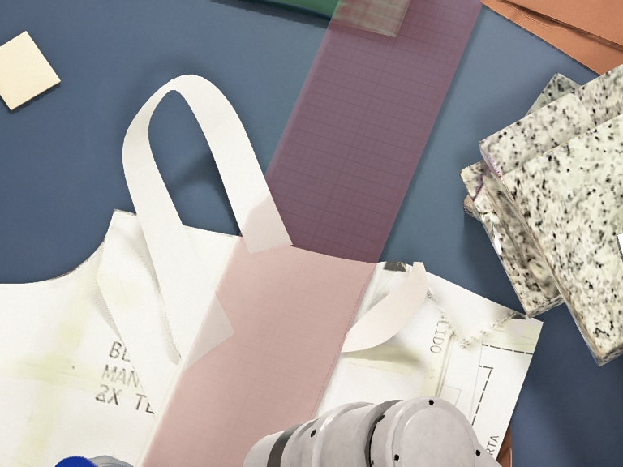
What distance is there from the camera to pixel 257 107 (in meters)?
1.80

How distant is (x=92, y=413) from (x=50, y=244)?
134 mm

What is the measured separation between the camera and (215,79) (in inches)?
71.56

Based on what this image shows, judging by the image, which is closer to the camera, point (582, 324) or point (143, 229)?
point (582, 324)

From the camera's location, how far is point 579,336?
1.71 meters

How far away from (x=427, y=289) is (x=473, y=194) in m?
0.07

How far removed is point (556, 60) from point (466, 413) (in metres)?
0.27

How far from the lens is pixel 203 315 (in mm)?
1751

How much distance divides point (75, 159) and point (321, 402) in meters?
0.26

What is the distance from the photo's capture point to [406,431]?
1333 millimetres

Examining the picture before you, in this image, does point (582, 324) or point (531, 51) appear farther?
point (531, 51)

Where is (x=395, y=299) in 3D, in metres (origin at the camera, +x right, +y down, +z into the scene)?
(0.057, 0.045, 1.713)

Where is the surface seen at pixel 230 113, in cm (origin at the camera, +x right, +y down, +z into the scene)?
(-5.7, -8.5, 178.1)

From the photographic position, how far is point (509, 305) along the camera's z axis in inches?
67.82

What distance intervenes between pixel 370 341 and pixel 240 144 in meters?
0.17

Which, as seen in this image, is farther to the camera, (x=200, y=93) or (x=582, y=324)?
(x=200, y=93)

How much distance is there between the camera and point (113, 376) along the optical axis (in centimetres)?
174.8

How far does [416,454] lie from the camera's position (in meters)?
1.33

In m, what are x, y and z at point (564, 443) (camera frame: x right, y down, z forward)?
(0.170, 0.141, 1.684)

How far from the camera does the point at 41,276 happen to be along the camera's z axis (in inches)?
70.43

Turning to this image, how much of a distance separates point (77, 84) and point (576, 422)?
1.463 ft
